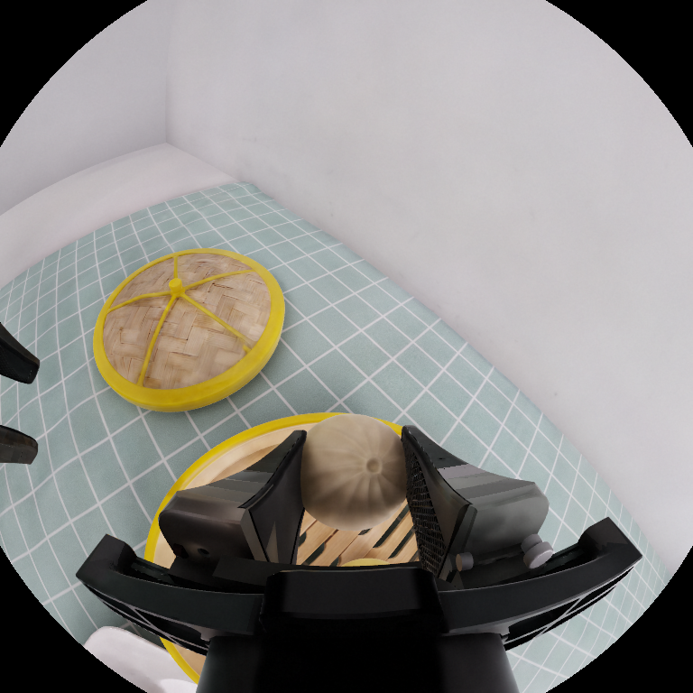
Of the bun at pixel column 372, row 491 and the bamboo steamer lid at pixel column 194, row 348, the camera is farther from the bamboo steamer lid.
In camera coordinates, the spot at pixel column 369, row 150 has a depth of 29.0 centimeters.
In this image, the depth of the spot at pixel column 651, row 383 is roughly 16.3 centimeters.
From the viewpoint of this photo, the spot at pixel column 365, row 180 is 32.0 centimeters away.
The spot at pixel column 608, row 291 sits 17.7 centimeters from the camera.
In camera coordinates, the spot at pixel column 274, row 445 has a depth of 18.3 centimeters.
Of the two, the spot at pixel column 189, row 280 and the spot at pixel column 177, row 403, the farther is the spot at pixel column 189, row 280.
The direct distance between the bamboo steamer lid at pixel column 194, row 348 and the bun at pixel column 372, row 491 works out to 19.8 centimeters.
